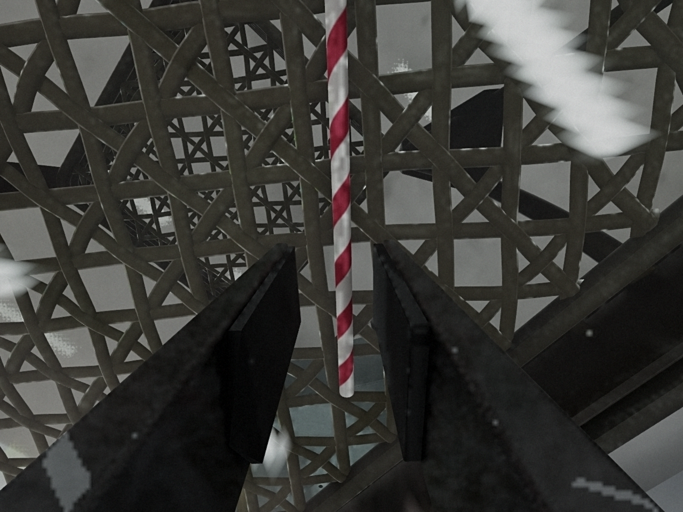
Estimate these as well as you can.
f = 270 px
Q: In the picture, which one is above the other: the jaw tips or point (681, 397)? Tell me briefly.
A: The jaw tips appear above point (681, 397) in the picture.
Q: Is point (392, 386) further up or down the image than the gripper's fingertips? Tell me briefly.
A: Point (392, 386) is further down in the image.
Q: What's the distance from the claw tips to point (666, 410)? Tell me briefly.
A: About 15.9 cm from point (666, 410).
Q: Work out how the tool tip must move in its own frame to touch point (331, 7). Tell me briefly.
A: You'd move 0.1 cm to the left, 8.3 cm up and 1.0 cm forward.
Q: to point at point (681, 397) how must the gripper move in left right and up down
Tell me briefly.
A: 15.0 cm to the right and 5.7 cm down, then it's aligned.
